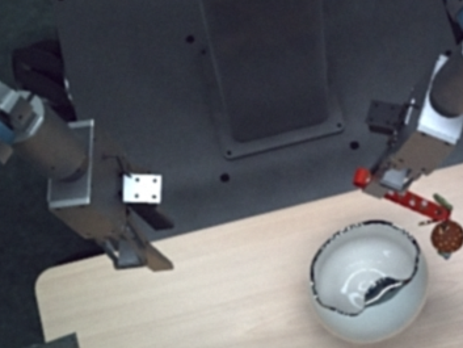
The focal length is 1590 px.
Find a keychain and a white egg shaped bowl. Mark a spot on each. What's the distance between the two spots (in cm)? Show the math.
Keychain: at (446, 231), depth ≈ 170.8 cm
White egg shaped bowl: at (379, 294), depth ≈ 173.7 cm
Offset in the image plane ≈ 10.0 cm
Depth offset = 173.7 - 170.8 = 2.9 cm
Distance = sqrt(offset in the image plane^2 + depth offset^2) = sqrt(10.0^2 + 2.9^2) = 10.4 cm
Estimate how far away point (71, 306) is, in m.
1.84
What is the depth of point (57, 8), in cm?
231.0
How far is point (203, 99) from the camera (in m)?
2.26
